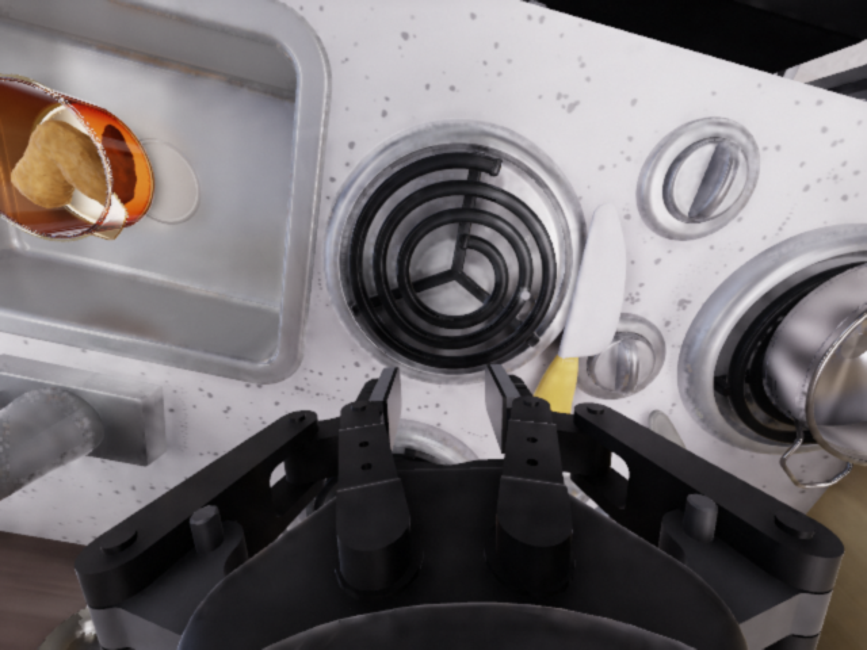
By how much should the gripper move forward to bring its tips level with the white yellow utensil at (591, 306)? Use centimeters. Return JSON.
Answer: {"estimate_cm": 2.5}
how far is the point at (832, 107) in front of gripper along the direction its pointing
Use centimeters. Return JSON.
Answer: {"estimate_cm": 2.9}
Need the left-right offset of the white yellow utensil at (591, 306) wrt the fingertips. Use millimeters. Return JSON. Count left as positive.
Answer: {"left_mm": -74}
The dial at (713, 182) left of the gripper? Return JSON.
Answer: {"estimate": false}
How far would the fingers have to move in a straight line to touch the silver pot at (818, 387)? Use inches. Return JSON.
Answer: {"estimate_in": 7.7}
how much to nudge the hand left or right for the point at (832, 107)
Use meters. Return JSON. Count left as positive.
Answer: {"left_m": -0.173}
